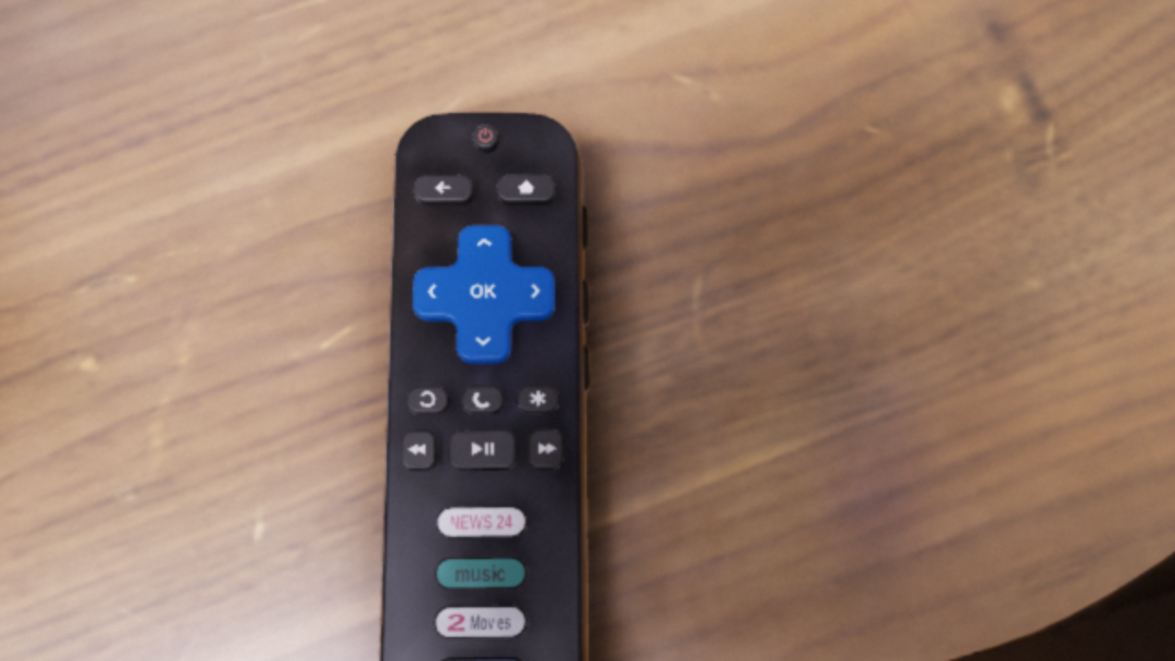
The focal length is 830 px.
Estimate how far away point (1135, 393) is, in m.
0.19
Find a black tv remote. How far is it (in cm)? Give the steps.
Location: (504, 304)
Endpoints: (384, 452), (586, 453)
Apparent span = sqrt((586 - 384)**2 + (453 - 452)**2) = 202 px
Real span ~ 4.1 cm
Depth = focal length * real span / apparent span = 830 * 4.1 / 202 = 16.8 cm
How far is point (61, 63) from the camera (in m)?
0.20
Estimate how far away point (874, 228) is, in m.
0.20
